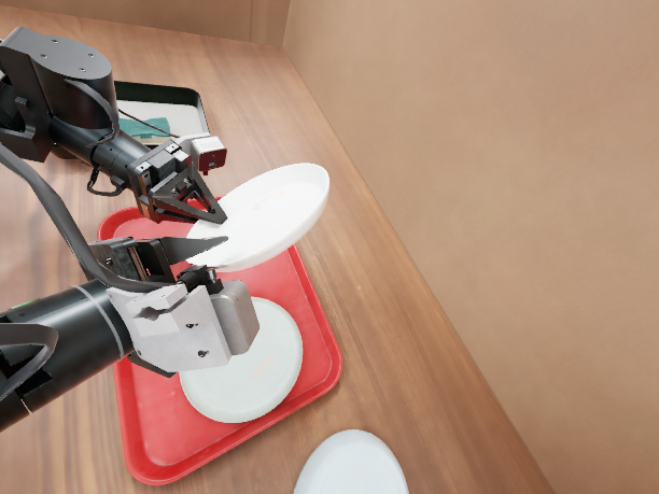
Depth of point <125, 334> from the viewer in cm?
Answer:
Approx. 16 cm.
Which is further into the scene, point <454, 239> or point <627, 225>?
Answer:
Point <454, 239>.
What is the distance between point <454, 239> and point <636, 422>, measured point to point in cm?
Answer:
Approx. 35 cm.
